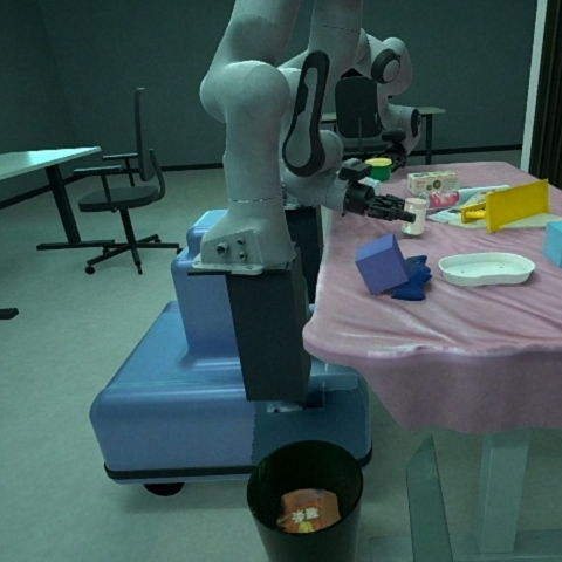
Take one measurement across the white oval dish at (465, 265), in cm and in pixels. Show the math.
Physical span ≈ 17.0 cm
Edges: (442, 272), (534, 265)
Apparent span = √((534 − 442)² + (272 − 265)²) = 92 px
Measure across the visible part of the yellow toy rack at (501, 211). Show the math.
Physical span ≈ 8.7 cm
Edges: (501, 189), (510, 223)
Apparent span = √((510 − 501)² + (223 − 189)²) = 35 px
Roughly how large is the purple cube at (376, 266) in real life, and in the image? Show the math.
Physical span ≈ 8.2 cm
Edges: (360, 273), (402, 256)
Apparent span = √((402 − 360)² + (273 − 256)²) = 45 px
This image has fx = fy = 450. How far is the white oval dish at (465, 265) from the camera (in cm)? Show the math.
Depth = focal length × physical span ÷ apparent span = 450 × 17.0 ÷ 92 = 83.2 cm
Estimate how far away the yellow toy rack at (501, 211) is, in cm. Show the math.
Depth = focal length × physical span ÷ apparent span = 450 × 8.7 ÷ 35 = 111.9 cm
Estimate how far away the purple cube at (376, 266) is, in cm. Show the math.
Depth = focal length × physical span ÷ apparent span = 450 × 8.2 ÷ 45 = 82.0 cm
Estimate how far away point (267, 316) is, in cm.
97.0
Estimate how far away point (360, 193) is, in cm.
105.3
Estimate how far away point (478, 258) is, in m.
0.876
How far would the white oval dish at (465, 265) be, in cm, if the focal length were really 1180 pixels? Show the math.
Depth = focal length × physical span ÷ apparent span = 1180 × 17.0 ÷ 92 = 218.0 cm
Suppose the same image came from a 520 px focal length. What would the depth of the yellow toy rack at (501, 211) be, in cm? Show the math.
Depth = focal length × physical span ÷ apparent span = 520 × 8.7 ÷ 35 = 129.3 cm
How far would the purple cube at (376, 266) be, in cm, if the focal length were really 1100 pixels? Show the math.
Depth = focal length × physical span ÷ apparent span = 1100 × 8.2 ÷ 45 = 200.4 cm
